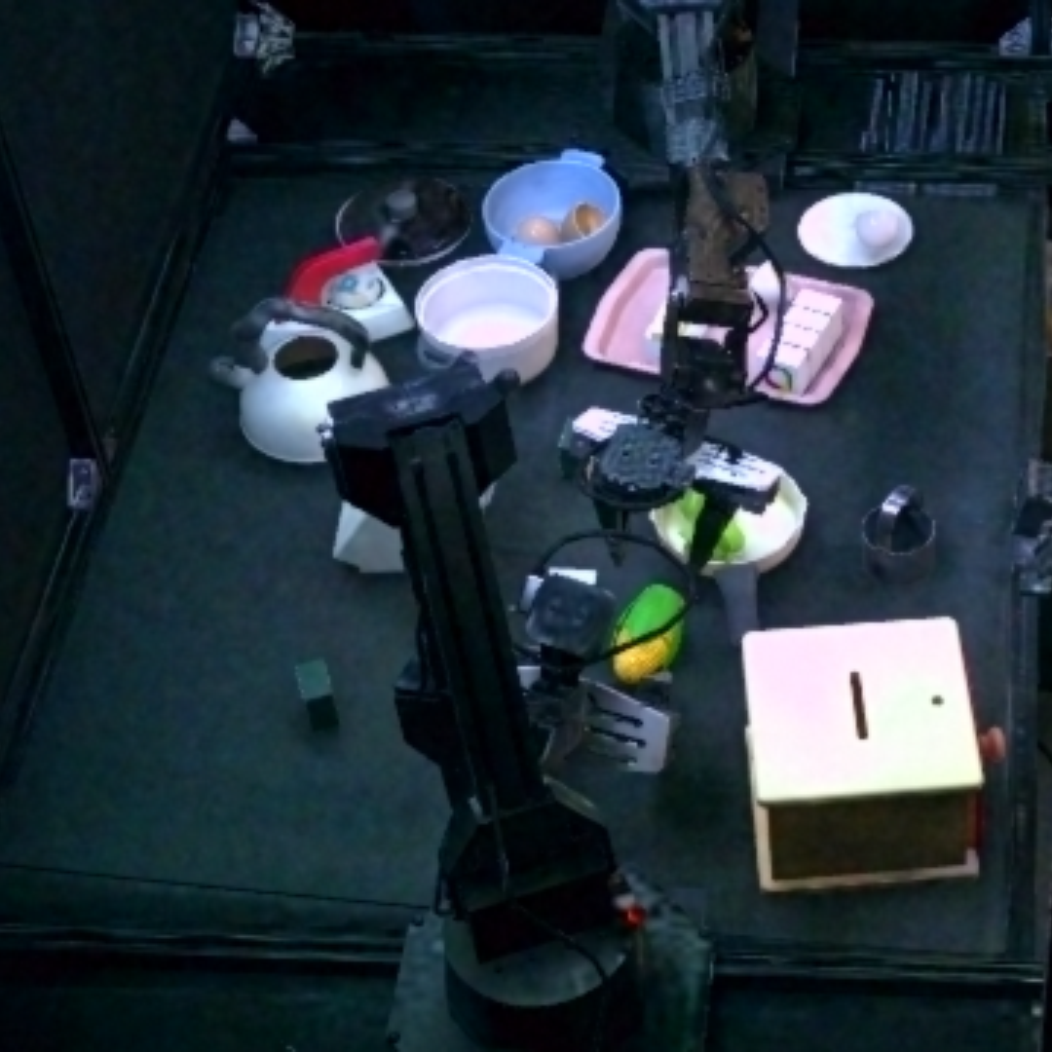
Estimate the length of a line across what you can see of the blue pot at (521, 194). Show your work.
Physical span ~ 12.3 cm
Opposite edges: (491, 244), (619, 193)
Span in the image = sqrt((619 - 491)**2 + (244 - 193)**2) = 138 px
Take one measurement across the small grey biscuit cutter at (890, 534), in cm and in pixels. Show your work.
Physical span ~ 5.5 cm
Opposite edges: (862, 534), (934, 534)
Span in the image = 934 - 862 = 72 px
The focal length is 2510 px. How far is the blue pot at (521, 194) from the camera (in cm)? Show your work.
Depth = focal length * physical span / span in the image = 2510 * 12.3 / 138 = 223.7 cm
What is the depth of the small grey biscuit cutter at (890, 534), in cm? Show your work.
Depth = focal length * physical span / span in the image = 2510 * 5.5 / 72 = 191.7 cm
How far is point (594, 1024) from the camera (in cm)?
156.3
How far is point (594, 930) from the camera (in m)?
1.57
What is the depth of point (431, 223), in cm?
221.3
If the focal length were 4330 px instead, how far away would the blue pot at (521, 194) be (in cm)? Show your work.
Depth = focal length * physical span / span in the image = 4330 * 12.3 / 138 = 385.9 cm
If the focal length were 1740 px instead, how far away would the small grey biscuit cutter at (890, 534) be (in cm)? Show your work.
Depth = focal length * physical span / span in the image = 1740 * 5.5 / 72 = 132.9 cm
